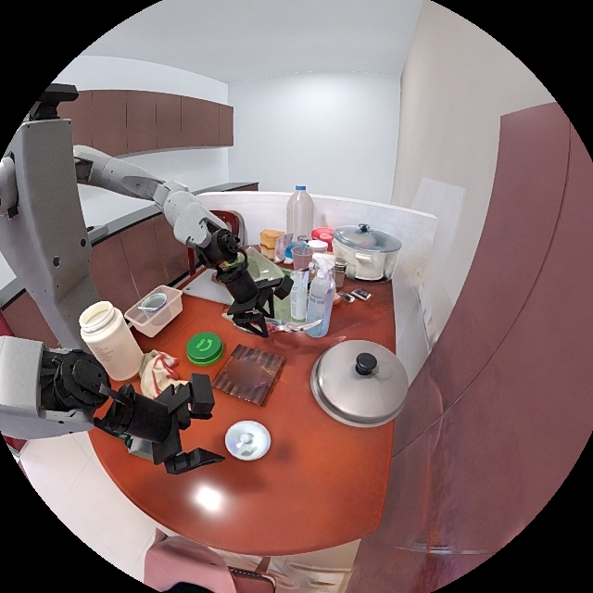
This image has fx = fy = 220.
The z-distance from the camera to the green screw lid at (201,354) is 20.9 inches.
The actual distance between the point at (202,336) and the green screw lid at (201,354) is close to 2.6 inches.
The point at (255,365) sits 21.0 inches from the camera.
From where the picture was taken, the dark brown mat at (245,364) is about 21.1 inches away.
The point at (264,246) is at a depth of 41.6 inches.
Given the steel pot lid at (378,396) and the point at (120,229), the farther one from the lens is the point at (120,229).
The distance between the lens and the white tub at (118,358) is 16.1 inches.
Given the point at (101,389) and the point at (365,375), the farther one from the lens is the point at (365,375).
